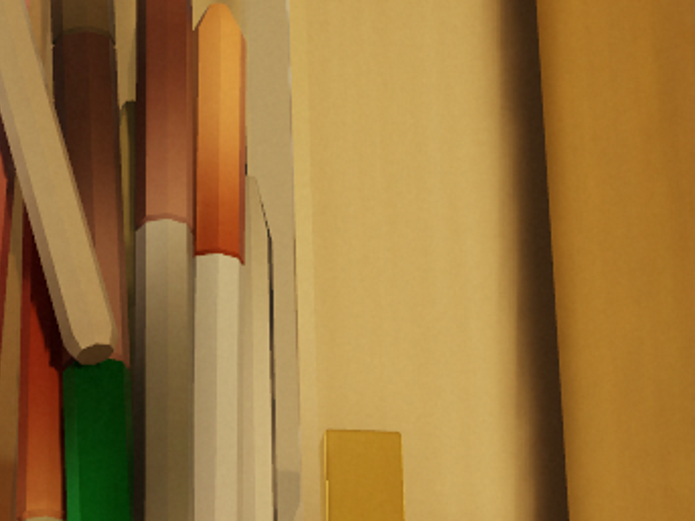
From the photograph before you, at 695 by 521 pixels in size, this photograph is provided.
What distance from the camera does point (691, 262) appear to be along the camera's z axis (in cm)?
57.1

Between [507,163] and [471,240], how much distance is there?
1.8 centimetres

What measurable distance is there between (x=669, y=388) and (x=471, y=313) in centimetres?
9.2

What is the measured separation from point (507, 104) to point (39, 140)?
11.7 cm

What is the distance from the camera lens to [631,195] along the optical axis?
2.015 ft

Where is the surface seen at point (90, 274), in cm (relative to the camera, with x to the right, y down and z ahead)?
(-4.1, 0.2, 59.2)

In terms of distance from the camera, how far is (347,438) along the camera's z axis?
60.8cm

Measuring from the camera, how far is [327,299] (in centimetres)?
66.5

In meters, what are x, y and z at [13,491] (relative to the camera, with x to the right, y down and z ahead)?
(-0.054, 0.037, 0.597)

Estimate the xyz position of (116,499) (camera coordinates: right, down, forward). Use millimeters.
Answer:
(-36, 37, 583)

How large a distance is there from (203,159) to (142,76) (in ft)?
0.06

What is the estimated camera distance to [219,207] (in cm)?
61.7

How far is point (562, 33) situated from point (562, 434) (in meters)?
0.07

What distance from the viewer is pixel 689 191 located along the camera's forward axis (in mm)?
574

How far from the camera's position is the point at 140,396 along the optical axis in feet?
1.95

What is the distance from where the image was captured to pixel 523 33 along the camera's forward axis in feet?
2.29

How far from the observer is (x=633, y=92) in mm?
616

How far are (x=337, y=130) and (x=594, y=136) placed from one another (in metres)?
0.06
